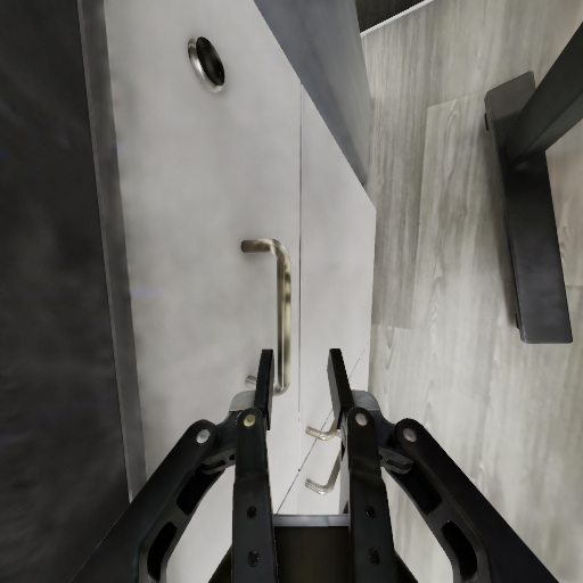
Between pixel 232,183 and the cabinet door located at 322,218, the lens is nearest to pixel 232,183.
Along the optical axis, pixel 409,366 is offset behind the drawer located at 292,506 by 0.528 metres.
From the cabinet door located at 322,218 to the drawer located at 292,506 it is 0.355 metres.
Given pixel 426,73 and pixel 142,149, the farther one from the lens is pixel 426,73.
Measured from the camera, pixel 341,295 is 0.383 metres away.
Relative to the camera, pixel 493,489 sits at a depth of 0.697 metres.
Measured from the camera, pixel 129,468 is 0.111 metres away.
